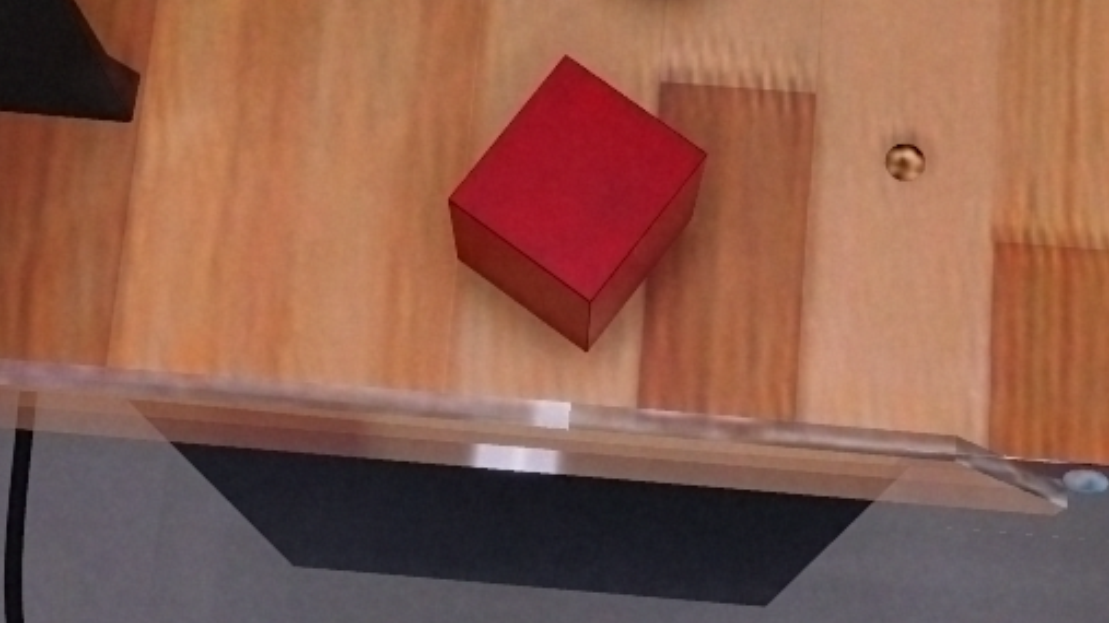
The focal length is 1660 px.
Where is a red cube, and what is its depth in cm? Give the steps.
Pixel: (609, 178)
Opposite edges: (504, 292), (646, 111)
Size in the image = √((646 - 504)² + (292 - 111)²) = 230 px
True size ≈ 4.0 cm
Distance = focal length × true size / size in the image = 1660 × 4.0 / 230 = 28.9 cm
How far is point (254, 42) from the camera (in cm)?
30.0
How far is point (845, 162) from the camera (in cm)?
29.4
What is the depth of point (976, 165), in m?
0.293
